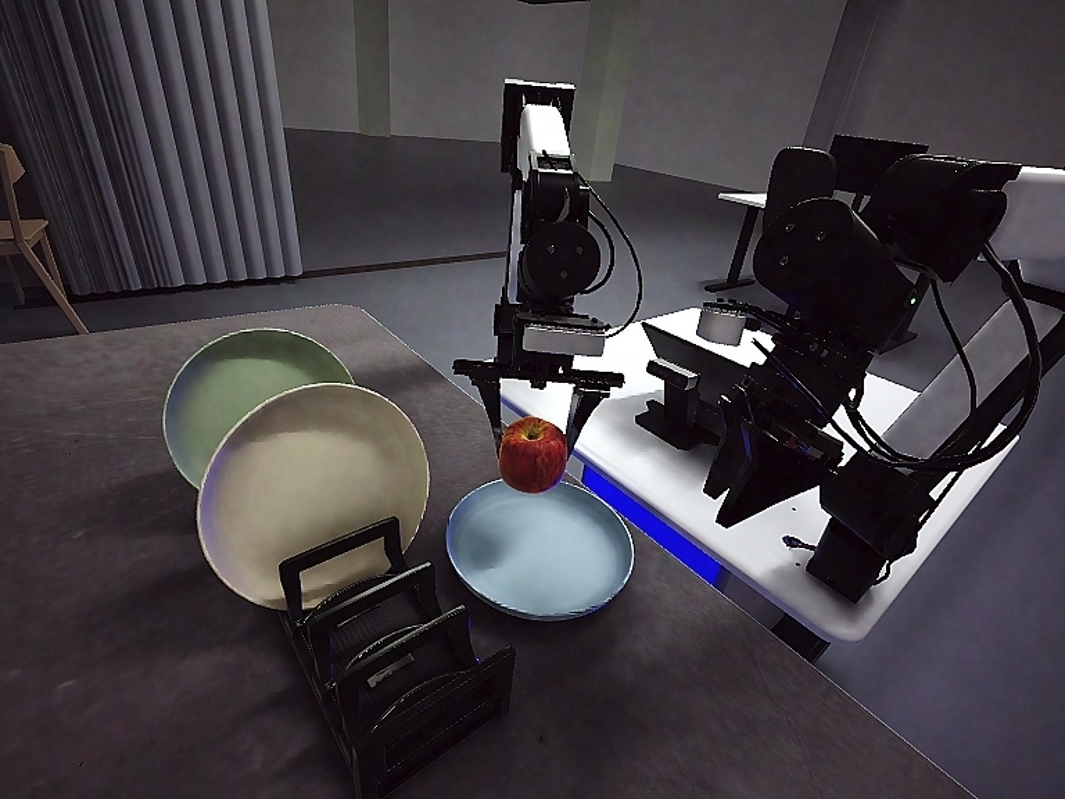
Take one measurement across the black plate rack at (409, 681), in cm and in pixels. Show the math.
Real span ~ 18.5 cm
Edge pixels: (354, 531), (447, 751)
Span in pixels = sqrt((447 - 354)**2 + (751 - 531)**2) = 239 px
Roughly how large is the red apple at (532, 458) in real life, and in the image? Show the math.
Real span ~ 7.4 cm
Edge pixels: (525, 492), (541, 419)
Span in pixels = sqrt((541 - 525)**2 + (492 - 419)**2) = 75 px
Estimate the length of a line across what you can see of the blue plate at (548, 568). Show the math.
Real span ~ 19.3 cm
Edge pixels: (446, 548), (633, 553)
Span in pixels = sqrt((633 - 446)**2 + (553 - 548)**2) = 187 px
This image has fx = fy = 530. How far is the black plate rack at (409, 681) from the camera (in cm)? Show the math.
Distance from the camera = focal length * real span / span in pixels = 530 * 18.5 / 239 = 41.0 cm
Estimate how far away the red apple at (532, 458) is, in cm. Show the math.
Distance from the camera = focal length * real span / span in pixels = 530 * 7.4 / 75 = 52.3 cm
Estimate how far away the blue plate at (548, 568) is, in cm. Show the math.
Distance from the camera = focal length * real span / span in pixels = 530 * 19.3 / 187 = 54.7 cm
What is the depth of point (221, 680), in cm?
41.3
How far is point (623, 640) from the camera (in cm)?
48.4
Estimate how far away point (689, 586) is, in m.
0.549
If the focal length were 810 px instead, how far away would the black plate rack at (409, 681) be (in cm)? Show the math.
Distance from the camera = focal length * real span / span in pixels = 810 * 18.5 / 239 = 62.7 cm
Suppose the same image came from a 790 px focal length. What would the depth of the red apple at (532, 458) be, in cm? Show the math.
Distance from the camera = focal length * real span / span in pixels = 790 * 7.4 / 75 = 77.9 cm
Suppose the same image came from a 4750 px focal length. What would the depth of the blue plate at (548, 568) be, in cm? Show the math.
Distance from the camera = focal length * real span / span in pixels = 4750 * 19.3 / 187 = 490.2 cm
